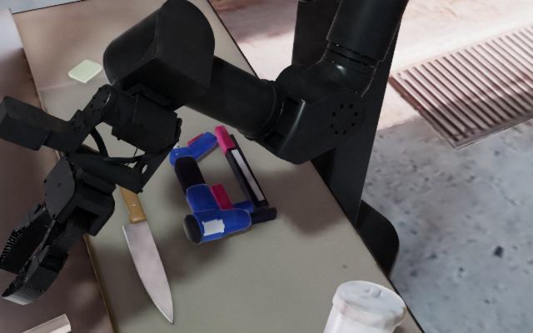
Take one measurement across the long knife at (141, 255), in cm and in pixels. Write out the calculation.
Physical size ~ 3.9 cm
Opposite edges: (132, 258), (157, 250)
Size in pixels = sqrt((157 - 132)**2 + (258 - 250)**2) = 26 px
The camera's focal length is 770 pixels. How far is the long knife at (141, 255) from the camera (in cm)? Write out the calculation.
Distance from the camera = focal length * physical size / size in pixels = 770 * 3.9 / 26 = 115.5 cm
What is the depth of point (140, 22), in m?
0.859
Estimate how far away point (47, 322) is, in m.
0.999
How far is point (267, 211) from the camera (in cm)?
121.2
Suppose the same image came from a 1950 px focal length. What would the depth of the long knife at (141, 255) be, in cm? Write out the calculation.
Distance from the camera = focal length * physical size / size in pixels = 1950 * 3.9 / 26 = 292.5 cm
